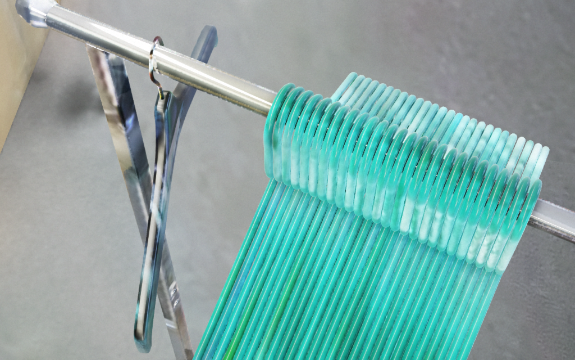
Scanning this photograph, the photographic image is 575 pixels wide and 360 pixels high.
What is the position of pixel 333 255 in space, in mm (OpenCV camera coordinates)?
(44, 72, 834)

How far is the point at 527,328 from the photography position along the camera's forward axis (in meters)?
2.371

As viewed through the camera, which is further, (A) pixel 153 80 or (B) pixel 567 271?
(B) pixel 567 271

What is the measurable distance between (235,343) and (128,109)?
27.6 cm

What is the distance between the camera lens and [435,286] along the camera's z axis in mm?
812

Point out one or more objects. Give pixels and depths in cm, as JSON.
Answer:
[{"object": "green hanger", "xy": [267, 342], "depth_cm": 83.0}, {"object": "silver clothes rail", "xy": [108, 74], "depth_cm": 85.9}]

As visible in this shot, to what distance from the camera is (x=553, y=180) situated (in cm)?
262.1

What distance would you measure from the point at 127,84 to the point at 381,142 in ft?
0.976

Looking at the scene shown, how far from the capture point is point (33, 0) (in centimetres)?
83.5

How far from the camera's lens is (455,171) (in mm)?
729

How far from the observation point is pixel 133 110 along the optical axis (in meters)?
0.937

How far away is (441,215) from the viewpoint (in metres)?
0.744

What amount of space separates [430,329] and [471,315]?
40 mm

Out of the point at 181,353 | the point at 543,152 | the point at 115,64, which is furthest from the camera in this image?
the point at 181,353

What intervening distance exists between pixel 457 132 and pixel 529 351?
153.5 cm

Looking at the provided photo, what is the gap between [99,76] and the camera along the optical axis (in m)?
0.870

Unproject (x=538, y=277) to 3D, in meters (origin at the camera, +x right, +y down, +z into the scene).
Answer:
(0.709, 0.273, 2.452)

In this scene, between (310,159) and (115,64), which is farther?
(115,64)
